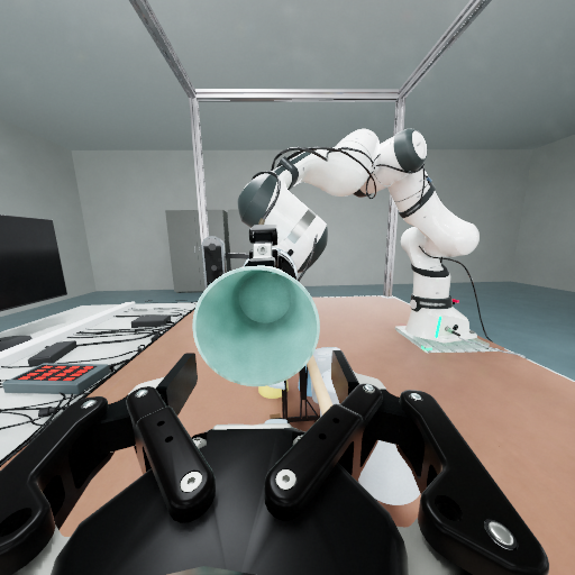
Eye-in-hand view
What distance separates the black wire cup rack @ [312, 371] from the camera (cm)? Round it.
32 cm
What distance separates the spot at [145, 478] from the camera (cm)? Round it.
7 cm
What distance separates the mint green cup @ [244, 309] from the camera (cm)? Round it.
21 cm
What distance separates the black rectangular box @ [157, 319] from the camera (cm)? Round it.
105 cm
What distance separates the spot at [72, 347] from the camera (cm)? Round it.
82 cm
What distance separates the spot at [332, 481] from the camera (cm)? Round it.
7 cm
